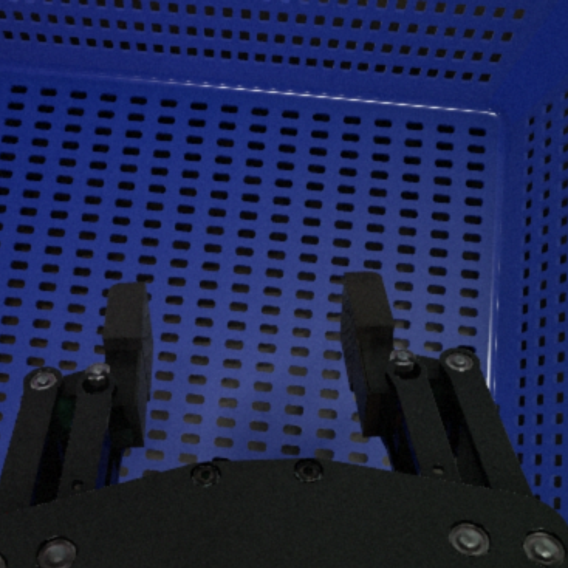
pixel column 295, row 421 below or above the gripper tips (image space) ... below
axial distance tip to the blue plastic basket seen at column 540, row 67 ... 0.151 m
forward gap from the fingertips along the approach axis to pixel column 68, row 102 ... 0.174 m
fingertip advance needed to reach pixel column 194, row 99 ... 0.173 m
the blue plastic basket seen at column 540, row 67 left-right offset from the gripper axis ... 0.114 m to the right
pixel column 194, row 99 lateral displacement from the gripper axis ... 0.013 m to the left
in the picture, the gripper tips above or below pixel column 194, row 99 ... below
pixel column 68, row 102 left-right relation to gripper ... left
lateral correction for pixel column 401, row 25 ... 0.062 m to the right
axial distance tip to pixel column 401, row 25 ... 0.155 m
